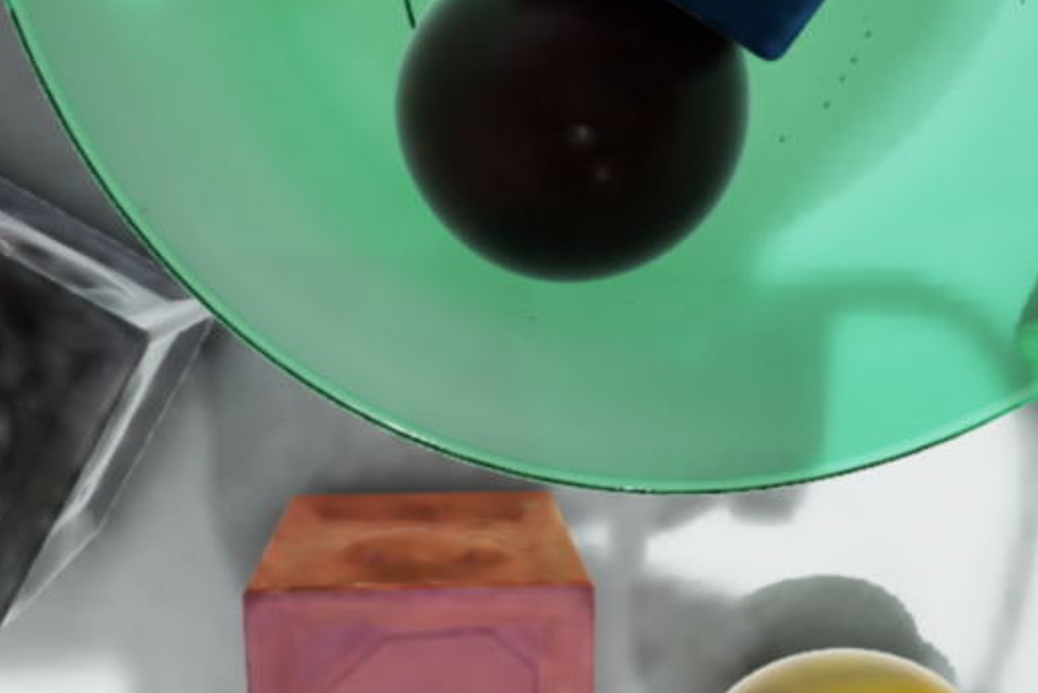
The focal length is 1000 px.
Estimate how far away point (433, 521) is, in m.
0.194
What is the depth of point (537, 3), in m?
0.135
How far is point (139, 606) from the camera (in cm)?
20.6
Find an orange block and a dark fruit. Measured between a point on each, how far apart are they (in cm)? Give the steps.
Orange block: at (464, 641), depth ≈ 15.4 cm
Dark fruit: at (537, 66), depth ≈ 13.4 cm
Offset across the image ≈ 8.2 cm
Depth offset = 15.4 - 13.4 = 2.0 cm
Total distance = √(offset across the image² + depth offset²) = √(8.2² + 2.0²) = 8.4 cm
